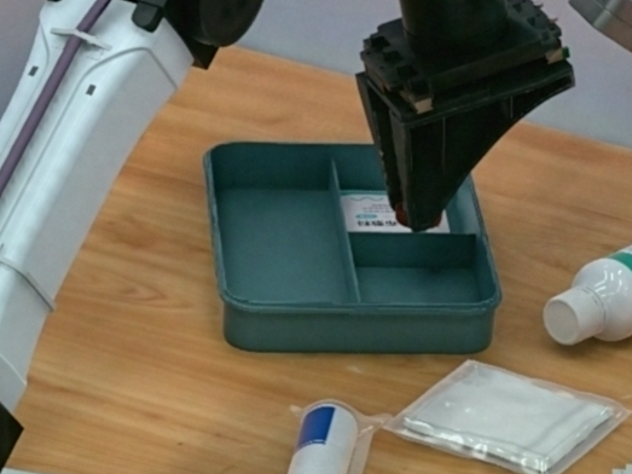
Which of these is closer to the viewer: the point at <626, 92> or the white gauze pack at <540, 418>? Answer in a sentence.
For the point at <626, 92> versus the white gauze pack at <540, 418>, closer to the camera is the white gauze pack at <540, 418>.

Check whether the distance from the camera to the dark green tray at <419, 299> is below 4.3 m. Yes or no?
Yes

Give the depth of the point at <179, 335> relative to the camera. Answer in a sentence.
From where the picture was taken, the point at <179, 335> is about 2.26 m away.

Along the viewing direction, how far away is the point at <270, 351>? Answer in a sentence.
In this image, the depth of the point at <270, 351> is roughly 2.24 m.

For the log: distance between the point at <369, 356> and the white gauze pack at <540, 418>? Answer in a sentence.
Between the point at <369, 356> and the white gauze pack at <540, 418>, the distance is 0.13 m.

How far back from the lens is the point at <235, 213>? Answer in a sentence.
The point at <235, 213> sits 2.39 m from the camera.

What's the range from the camera to the point at <568, 387>? Answer in a sentence.
Measured from the camera, the point at <568, 387> is 2.22 m away.

How far is the point at <612, 330> from where the picture was taken? Answer in a sentence.
In this image, the depth of the point at <612, 330> is roughly 2.26 m.

